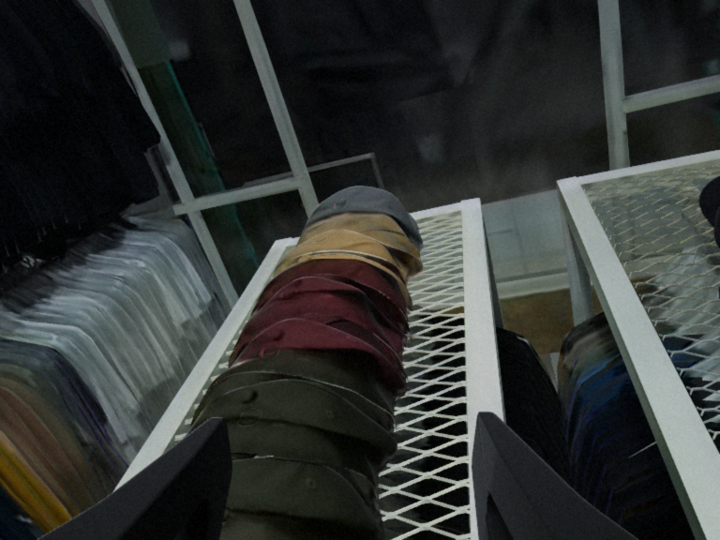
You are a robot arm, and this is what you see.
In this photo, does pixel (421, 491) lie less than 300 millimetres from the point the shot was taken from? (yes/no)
no

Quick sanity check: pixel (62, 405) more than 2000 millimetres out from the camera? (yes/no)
no

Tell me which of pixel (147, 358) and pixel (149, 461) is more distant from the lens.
pixel (147, 358)

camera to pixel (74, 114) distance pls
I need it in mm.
1642 millimetres

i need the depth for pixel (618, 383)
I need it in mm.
809 millimetres

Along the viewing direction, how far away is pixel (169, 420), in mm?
640 millimetres

